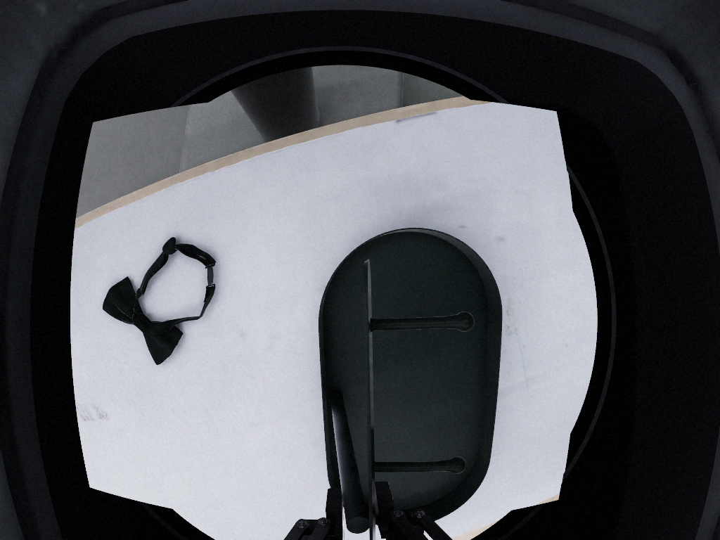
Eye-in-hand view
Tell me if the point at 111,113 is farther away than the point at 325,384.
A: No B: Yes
A: No
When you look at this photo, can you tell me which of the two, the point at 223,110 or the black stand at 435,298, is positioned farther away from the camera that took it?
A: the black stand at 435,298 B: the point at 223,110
B: the point at 223,110
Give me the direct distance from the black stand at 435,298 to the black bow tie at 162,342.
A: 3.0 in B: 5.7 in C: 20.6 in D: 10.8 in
D: 10.8 in
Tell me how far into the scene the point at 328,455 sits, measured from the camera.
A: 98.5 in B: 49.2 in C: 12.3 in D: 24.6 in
C: 12.3 in
